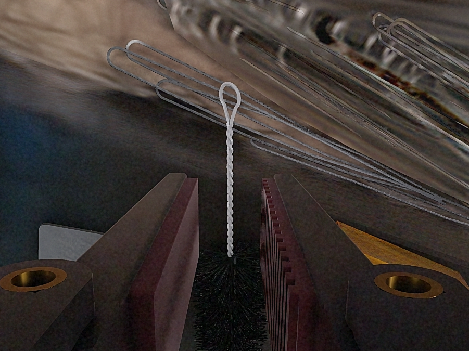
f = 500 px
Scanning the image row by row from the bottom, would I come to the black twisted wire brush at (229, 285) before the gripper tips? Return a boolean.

True

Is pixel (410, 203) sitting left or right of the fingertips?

right

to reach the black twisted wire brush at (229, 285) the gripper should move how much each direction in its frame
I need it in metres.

left by 0.000 / down by 0.030 / forward by 0.029

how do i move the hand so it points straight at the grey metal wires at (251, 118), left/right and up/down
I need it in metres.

right by 0.007 / up by 0.019

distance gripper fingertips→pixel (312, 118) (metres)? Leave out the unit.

0.075

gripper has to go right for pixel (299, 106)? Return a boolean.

True

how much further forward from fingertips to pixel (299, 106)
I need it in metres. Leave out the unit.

0.064

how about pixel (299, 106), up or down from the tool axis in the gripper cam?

up

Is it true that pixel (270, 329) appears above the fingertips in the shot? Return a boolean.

False

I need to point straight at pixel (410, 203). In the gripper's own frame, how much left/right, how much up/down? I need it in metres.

right by 0.070 / down by 0.013

